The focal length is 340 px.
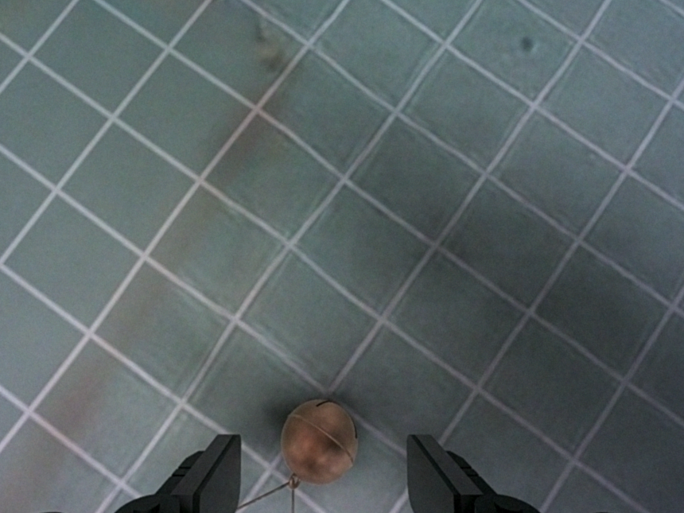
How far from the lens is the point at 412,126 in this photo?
0.15m

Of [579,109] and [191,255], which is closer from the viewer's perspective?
[191,255]

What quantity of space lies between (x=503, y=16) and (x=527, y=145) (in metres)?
0.06

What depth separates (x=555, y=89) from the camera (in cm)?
15.7

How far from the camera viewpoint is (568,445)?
13.7 centimetres

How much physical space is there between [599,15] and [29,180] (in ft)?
0.84

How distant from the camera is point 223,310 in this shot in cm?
13.3

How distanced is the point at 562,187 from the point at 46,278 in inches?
8.60

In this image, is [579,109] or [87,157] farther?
[579,109]

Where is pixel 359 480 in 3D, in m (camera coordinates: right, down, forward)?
(0.006, 0.089, 0.129)

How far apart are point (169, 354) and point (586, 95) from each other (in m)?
0.21

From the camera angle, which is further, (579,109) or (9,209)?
(579,109)

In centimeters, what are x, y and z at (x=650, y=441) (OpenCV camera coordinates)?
(12.2, 7.4, 14.0)

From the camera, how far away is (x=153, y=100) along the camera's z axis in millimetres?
142

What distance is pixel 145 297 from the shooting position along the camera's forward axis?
0.430ft

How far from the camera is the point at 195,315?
13.2 centimetres

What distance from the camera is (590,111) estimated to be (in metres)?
0.16

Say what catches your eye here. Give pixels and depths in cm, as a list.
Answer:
- small brown ornament (318, 456): 10.3 cm
